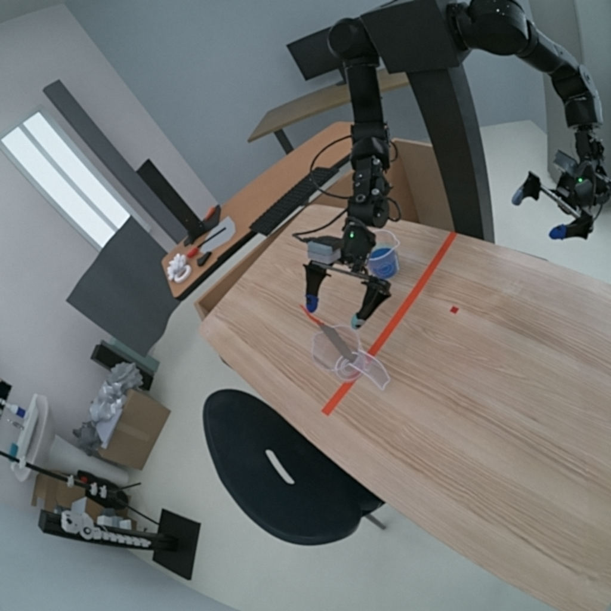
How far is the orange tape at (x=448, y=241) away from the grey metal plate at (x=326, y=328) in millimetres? Just about 396 mm.
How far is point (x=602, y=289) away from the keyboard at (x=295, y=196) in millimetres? Just about 977 mm.
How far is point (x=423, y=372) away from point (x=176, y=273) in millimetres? Just about 1018 mm.
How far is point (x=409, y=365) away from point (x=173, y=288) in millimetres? Just about 920 mm.
